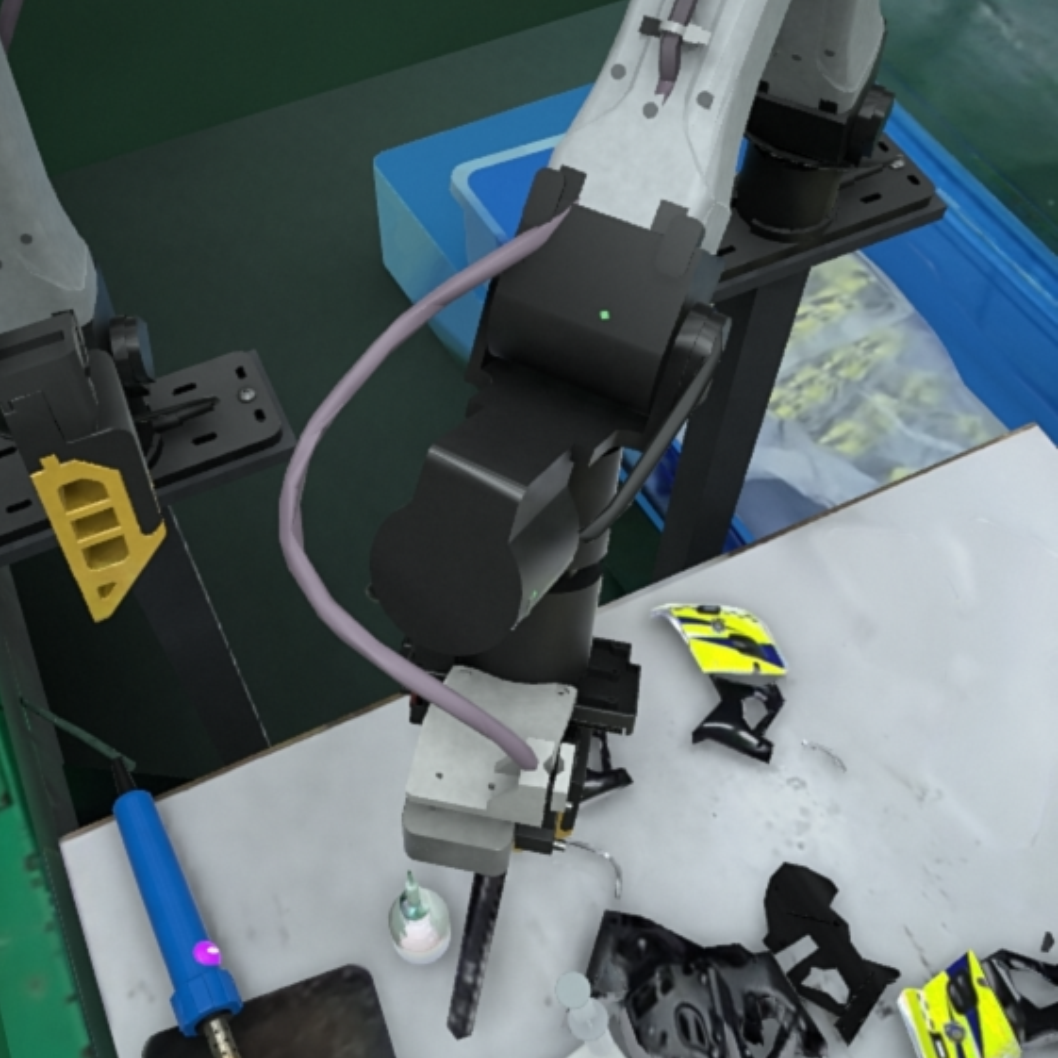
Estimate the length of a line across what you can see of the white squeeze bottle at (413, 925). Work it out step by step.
Actual size ≈ 2.8 cm
Endpoints: (388, 925), (450, 925)
Size in pixels = 450 − 388 = 62 px
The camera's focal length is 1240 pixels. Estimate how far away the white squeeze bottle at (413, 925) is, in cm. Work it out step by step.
Depth = focal length × actual size / size in pixels = 1240 × 2.8 / 62 = 56.0 cm
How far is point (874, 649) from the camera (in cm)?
67.1
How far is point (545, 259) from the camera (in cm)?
44.5
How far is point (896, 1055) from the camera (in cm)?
56.4
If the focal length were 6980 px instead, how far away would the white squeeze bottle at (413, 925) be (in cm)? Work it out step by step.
Depth = focal length × actual size / size in pixels = 6980 × 2.8 / 62 = 315.2 cm
